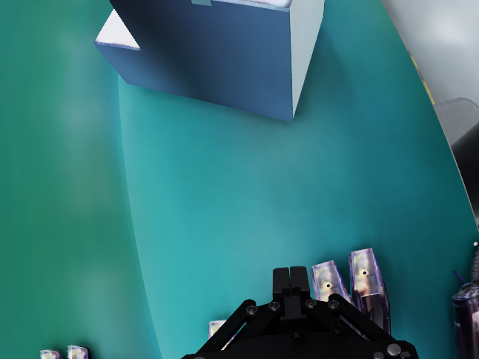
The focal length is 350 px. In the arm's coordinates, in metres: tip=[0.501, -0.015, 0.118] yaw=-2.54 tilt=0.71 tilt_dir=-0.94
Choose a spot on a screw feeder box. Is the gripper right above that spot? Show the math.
Screw feeder box: pixel (268, 1)
Spot straight below the gripper: (291, 267)
Error right in the image ≈ 0.000 m
Error up in the image ≈ 0.130 m
Image right, in the arm's axes = (cos(yaw), sin(yaw)) = (cos(-2.54), sin(-2.54)) = (-0.824, -0.566)
Image up, in the arm's axes = (-sin(yaw), cos(yaw)) = (0.566, -0.824)
Move = error right × image right + error up × image up = 0.000 × (-0.824, -0.566) + 0.130 × (0.566, -0.824) = (0.074, -0.107) m
Goal = tip + move = (0.501, -0.015) + (0.074, -0.107) = (0.575, -0.122) m
Distance to move = √(0.074² + (-0.107)²) = 0.130 m
Lined up (within 0.02 m)? 0.130 ≥ 0.02, so no
